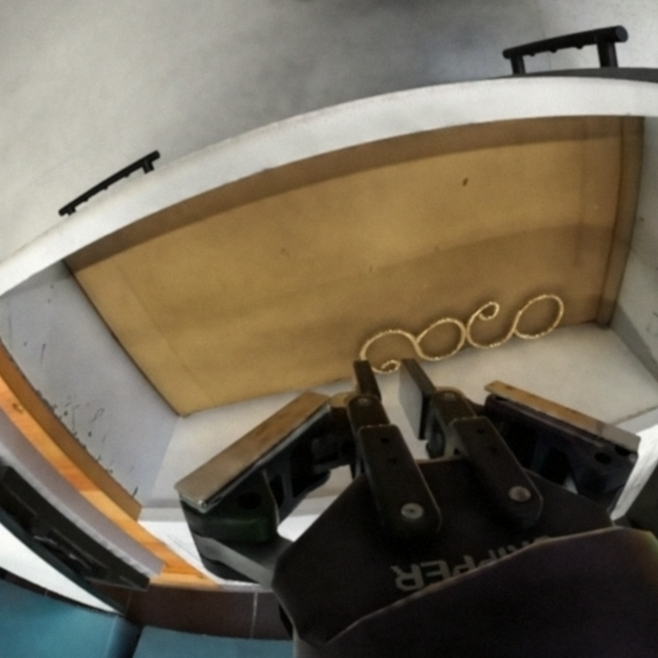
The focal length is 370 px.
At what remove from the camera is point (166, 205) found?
0.097 meters

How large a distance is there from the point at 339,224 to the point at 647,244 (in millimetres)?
174

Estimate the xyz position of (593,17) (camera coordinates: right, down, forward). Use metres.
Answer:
(0.503, -0.601, 0.399)

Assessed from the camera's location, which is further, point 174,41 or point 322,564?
point 174,41

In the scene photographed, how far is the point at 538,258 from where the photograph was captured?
192mm

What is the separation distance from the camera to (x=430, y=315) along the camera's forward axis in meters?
0.217

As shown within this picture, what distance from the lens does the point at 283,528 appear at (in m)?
0.174

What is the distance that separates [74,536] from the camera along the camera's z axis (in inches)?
6.27

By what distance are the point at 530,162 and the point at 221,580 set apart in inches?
13.40

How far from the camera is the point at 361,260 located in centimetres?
18.9

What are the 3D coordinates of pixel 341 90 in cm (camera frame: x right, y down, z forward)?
(2.1, -39.9, 53.4)

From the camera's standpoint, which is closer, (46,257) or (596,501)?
(596,501)

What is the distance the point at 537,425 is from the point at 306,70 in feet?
2.052

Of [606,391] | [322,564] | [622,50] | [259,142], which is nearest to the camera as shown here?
[322,564]

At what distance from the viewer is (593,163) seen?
0.147 m

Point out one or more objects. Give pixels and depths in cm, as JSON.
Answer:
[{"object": "curly gold wire", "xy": [477, 309], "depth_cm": 21.3}]

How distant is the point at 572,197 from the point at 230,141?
0.580ft

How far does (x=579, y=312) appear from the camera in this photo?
21.5 centimetres
